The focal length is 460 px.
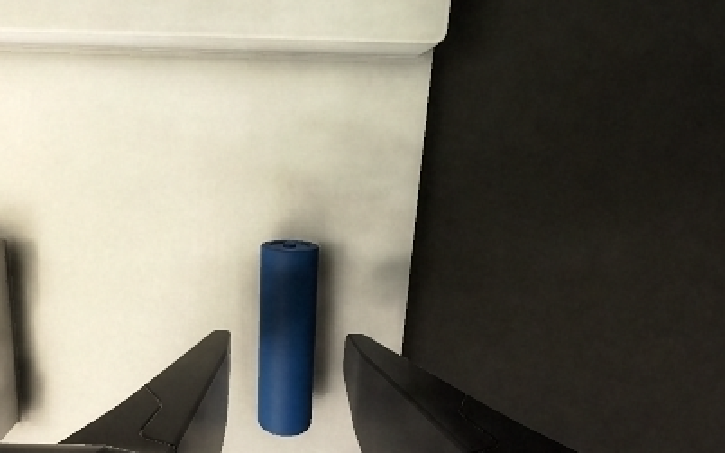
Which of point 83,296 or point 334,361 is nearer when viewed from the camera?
point 83,296

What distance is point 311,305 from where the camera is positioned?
0.11 meters

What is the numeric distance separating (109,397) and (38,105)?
0.271 ft

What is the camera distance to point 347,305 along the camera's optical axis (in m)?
0.13

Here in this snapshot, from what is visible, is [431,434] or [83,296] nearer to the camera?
[431,434]

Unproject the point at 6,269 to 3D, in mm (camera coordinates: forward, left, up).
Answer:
(102, 96, -12)

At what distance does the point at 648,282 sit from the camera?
0.511 feet

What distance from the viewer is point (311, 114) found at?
118 millimetres

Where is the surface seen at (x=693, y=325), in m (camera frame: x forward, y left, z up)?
(0.162, -0.090, -0.030)

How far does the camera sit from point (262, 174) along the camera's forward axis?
117 millimetres

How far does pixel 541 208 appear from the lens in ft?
0.47

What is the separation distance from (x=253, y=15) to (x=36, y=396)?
117mm

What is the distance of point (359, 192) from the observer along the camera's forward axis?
124mm

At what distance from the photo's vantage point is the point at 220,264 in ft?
0.39

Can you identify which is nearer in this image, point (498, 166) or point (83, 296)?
point (83, 296)

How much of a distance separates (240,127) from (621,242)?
0.11 meters

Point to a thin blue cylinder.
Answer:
(296, 387)

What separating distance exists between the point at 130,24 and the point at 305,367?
90 mm
